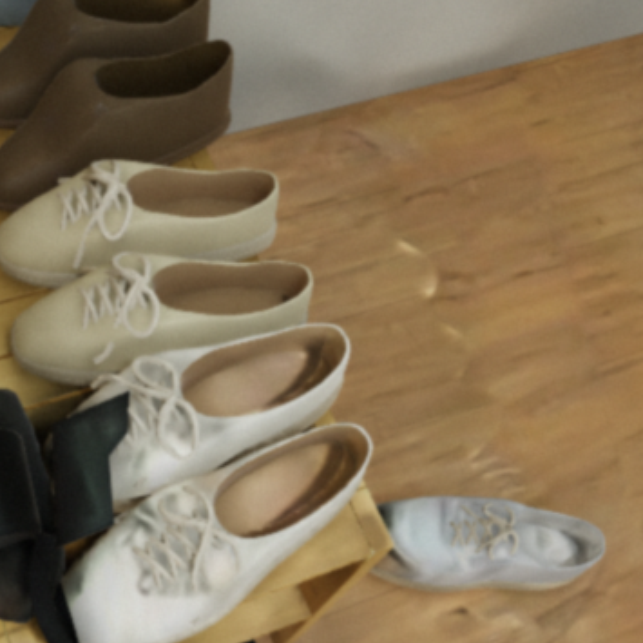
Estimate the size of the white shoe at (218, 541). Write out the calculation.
Real size ≈ 21.2 cm
Edges: (70, 615), (365, 468)
Size in the image = √((365 - 70)² + (615 - 468)²) = 330 px
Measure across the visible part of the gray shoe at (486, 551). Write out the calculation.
Real size ≈ 10.7 cm
Edges: (486, 498), (486, 586)
Size in the image = 586 - 498 = 88 px
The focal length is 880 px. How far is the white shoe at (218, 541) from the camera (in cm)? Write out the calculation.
Depth = focal length × real size / size in the image = 880 × 21.2 / 330 = 56.5 cm
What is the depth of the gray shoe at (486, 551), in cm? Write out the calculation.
Depth = focal length × real size / size in the image = 880 × 10.7 / 88 = 107.0 cm
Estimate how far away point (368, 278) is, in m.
1.247
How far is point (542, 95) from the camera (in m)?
1.430
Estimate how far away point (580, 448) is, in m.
1.159
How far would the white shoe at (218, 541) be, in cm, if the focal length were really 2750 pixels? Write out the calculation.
Depth = focal length × real size / size in the image = 2750 × 21.2 / 330 = 176.7 cm
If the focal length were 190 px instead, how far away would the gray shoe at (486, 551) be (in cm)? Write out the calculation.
Depth = focal length × real size / size in the image = 190 × 10.7 / 88 = 23.1 cm
